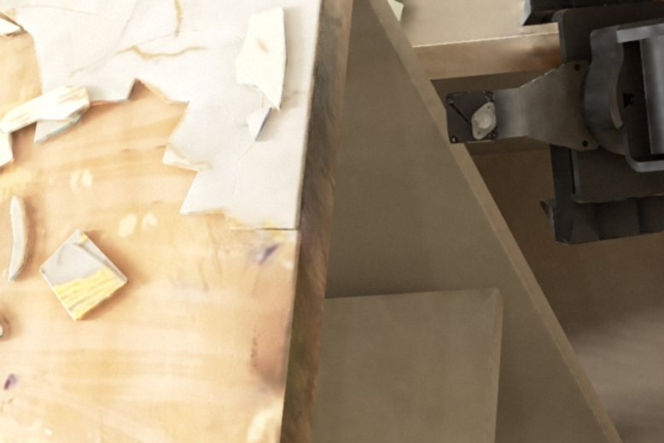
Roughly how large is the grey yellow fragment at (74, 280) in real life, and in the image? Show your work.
Physical span ≈ 2.8 cm
Edge pixels: (58, 296), (104, 255)
Apparent span = √((104 - 58)² + (296 - 255)²) = 62 px
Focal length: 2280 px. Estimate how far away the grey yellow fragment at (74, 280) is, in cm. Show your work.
Distance from the camera = focal length × physical span / apparent span = 2280 × 2.8 / 62 = 103.0 cm
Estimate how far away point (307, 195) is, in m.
1.033
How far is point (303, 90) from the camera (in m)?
1.053
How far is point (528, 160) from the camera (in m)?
2.062
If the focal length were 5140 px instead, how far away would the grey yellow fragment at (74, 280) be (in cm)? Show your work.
Distance from the camera = focal length × physical span / apparent span = 5140 × 2.8 / 62 = 232.1 cm
